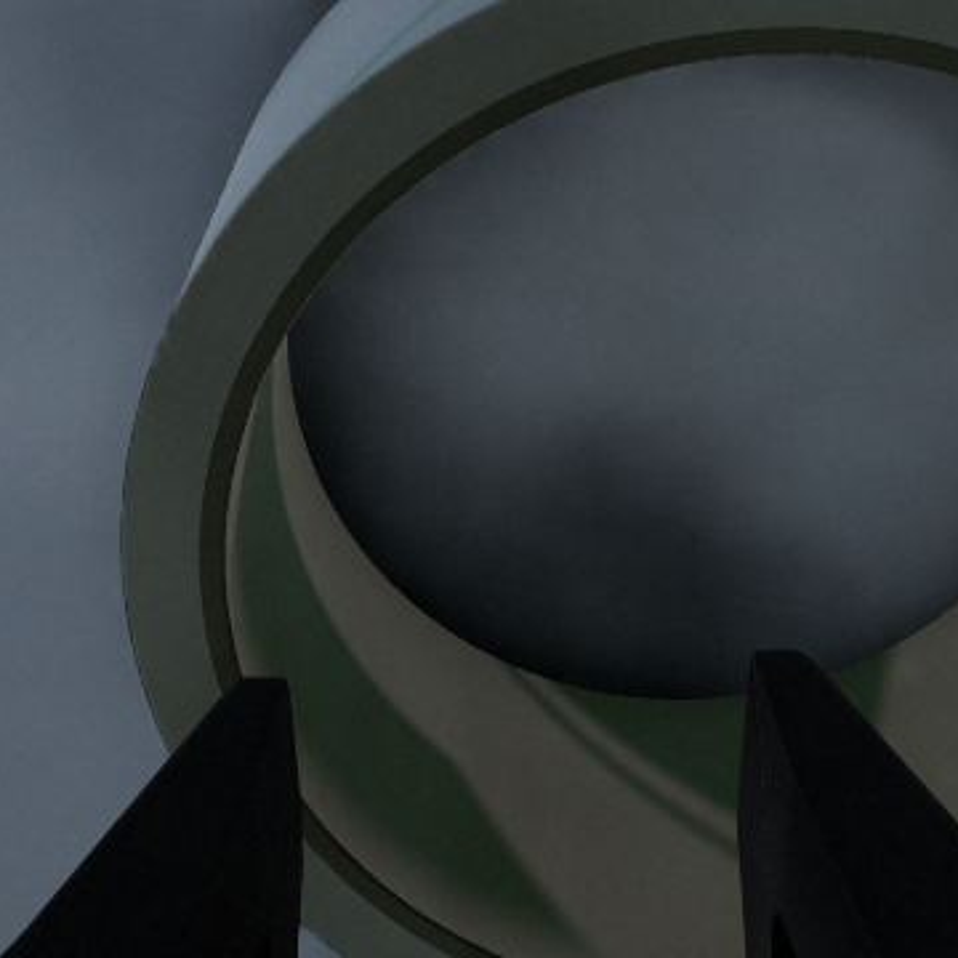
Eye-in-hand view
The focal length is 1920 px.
Query: Is the pointing axis of your fingers within 0.02 metres of pixel (339, 467)?
A. Yes
B. No
Result: B. No
Query: Pixel (171, 453): nearer than 0.08 metres to the end effector's fingertips?
A. No
B. Yes
Result: B. Yes
Query: How far should I advance the hand so its fingertips are level with pixel (339, 467)?
A. 0.095 metres
B. 0.067 metres
C. 0.047 metres
Result: B. 0.067 metres
